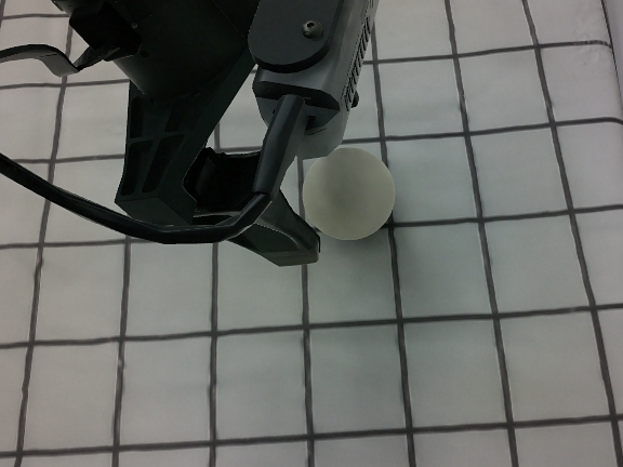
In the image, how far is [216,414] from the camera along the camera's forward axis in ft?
1.26

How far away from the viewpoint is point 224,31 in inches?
12.36

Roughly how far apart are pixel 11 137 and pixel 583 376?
0.945ft

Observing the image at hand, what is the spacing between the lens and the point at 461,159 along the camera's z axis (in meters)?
0.44

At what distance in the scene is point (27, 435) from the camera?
0.39 meters

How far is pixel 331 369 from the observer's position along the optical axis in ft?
1.29

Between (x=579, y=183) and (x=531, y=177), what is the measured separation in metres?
0.02

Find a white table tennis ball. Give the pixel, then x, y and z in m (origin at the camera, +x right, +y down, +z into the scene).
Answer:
(348, 187), at (0.015, -0.019, 0.392)

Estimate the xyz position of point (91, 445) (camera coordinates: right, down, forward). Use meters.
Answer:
(-0.089, 0.086, 0.383)

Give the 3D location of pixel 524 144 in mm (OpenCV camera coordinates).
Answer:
(99, -42, 442)

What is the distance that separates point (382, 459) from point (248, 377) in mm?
65

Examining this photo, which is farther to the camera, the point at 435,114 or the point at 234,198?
the point at 435,114

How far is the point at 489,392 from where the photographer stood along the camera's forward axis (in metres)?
0.38

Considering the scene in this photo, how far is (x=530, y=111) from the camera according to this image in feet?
1.48

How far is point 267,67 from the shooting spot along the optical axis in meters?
0.25

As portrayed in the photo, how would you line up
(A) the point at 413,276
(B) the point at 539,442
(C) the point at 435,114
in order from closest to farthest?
(B) the point at 539,442, (A) the point at 413,276, (C) the point at 435,114

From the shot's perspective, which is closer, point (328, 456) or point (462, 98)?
point (328, 456)

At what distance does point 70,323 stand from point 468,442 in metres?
0.18
